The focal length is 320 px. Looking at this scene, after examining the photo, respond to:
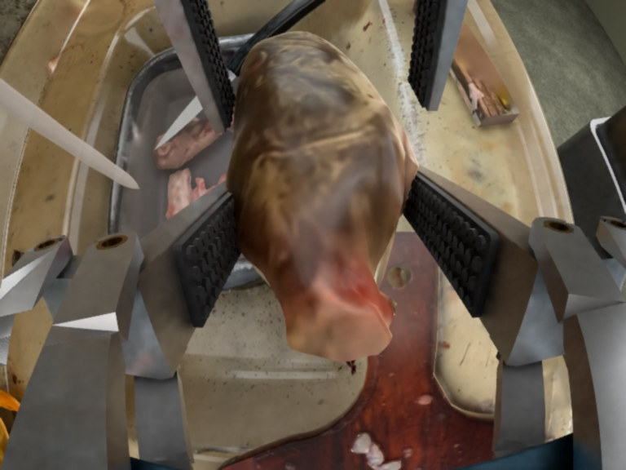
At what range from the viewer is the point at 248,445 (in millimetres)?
207

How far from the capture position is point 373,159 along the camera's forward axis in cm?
7.8

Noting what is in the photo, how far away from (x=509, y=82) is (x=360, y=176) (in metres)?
0.282

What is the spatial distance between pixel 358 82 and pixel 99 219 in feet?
1.000

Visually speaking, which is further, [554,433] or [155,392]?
[554,433]

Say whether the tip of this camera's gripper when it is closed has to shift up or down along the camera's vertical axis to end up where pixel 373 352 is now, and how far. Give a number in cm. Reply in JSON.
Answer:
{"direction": "down", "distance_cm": 4.7}

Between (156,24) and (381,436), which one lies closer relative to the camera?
(381,436)

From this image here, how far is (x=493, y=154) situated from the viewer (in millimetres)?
237

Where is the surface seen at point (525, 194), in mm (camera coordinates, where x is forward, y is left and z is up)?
(228, -179, 34)

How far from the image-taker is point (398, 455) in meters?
0.174

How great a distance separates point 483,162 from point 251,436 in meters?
0.292

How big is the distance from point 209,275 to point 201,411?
0.246 metres

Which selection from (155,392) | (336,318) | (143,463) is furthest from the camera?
(336,318)

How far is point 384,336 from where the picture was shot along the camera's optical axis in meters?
0.073

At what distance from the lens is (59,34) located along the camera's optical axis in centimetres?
29.3

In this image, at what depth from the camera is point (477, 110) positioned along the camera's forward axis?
233mm

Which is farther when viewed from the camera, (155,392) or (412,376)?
(412,376)

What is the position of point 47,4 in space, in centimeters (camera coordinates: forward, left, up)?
(25.8, 37.9, 32.9)

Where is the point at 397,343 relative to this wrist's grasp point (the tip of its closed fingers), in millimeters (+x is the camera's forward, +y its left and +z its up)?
(59, -46, -87)

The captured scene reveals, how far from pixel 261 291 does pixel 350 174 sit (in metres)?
0.269

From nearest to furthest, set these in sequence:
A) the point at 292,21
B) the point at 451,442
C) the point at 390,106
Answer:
1. the point at 451,442
2. the point at 390,106
3. the point at 292,21

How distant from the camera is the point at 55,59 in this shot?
295 mm

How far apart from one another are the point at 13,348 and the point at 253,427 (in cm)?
27.4

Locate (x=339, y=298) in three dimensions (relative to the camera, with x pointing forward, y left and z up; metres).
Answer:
(0.073, -0.006, -0.015)

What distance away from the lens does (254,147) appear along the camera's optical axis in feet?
0.285

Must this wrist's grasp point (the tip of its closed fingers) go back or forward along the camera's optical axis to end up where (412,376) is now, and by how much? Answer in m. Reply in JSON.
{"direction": "forward", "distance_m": 0.054}

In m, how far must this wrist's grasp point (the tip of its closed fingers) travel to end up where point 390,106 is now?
0.177
